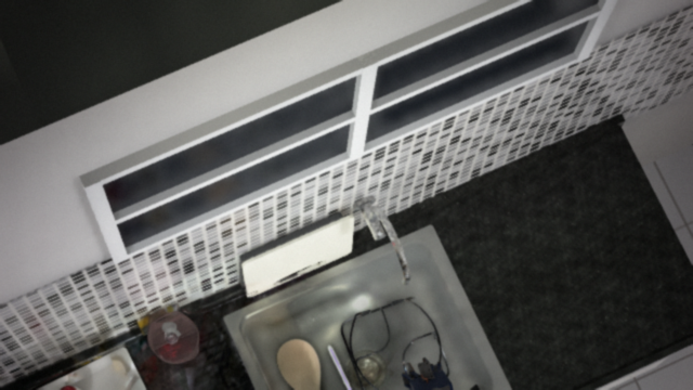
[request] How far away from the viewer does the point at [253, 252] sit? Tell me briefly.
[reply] 4.22 meters from the camera.
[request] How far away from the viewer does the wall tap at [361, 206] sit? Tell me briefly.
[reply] 4.27 meters from the camera.
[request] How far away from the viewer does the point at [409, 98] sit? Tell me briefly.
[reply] 3.58 meters from the camera.
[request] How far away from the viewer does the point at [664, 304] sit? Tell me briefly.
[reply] 4.57 meters from the camera.
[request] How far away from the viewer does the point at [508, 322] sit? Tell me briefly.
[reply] 4.55 meters from the camera.
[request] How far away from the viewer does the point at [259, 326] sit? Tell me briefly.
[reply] 4.63 meters from the camera.
